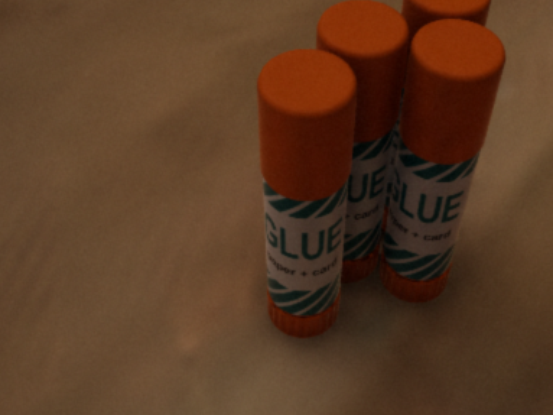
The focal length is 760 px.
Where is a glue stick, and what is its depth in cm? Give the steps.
Pixel: (422, 236)
Edges: (388, 216), (460, 229)
Size in the image = sqrt((460 - 388)**2 + (229 - 216)**2) = 73 px
Actual size ~ 1.8 cm
Distance = focal length * actual size / size in the image = 760 * 1.8 / 73 = 18.7 cm
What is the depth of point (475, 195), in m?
0.235
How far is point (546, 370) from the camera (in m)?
0.195
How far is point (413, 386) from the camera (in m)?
0.191
